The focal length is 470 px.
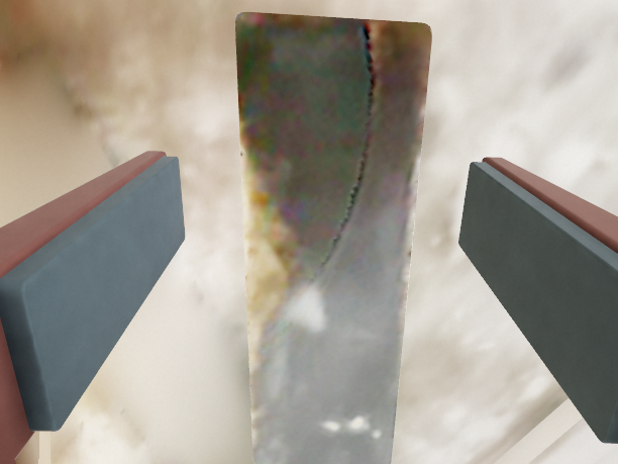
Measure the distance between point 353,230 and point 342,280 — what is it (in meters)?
0.015

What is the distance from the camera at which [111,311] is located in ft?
0.226

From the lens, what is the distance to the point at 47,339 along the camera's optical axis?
52 millimetres

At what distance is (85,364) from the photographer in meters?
0.061

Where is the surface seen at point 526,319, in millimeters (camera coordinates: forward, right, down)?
(74, 34, 14)

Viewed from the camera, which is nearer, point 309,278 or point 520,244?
point 520,244

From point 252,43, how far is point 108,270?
0.069 meters

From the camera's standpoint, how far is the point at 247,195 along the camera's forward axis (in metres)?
0.126

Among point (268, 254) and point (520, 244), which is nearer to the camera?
point (520, 244)

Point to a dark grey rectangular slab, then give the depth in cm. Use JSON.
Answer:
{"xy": [352, 169], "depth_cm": 12.3}

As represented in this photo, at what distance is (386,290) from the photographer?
5.34 inches

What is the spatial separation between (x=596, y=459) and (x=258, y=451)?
107 millimetres

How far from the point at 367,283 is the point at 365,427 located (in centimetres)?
5.2

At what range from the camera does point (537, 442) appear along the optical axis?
152 mm

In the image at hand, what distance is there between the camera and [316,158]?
0.122 m

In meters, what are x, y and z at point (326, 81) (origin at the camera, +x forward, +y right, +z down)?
(0.115, 0.004, -0.037)

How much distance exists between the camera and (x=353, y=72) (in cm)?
11.5

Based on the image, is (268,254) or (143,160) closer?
(143,160)
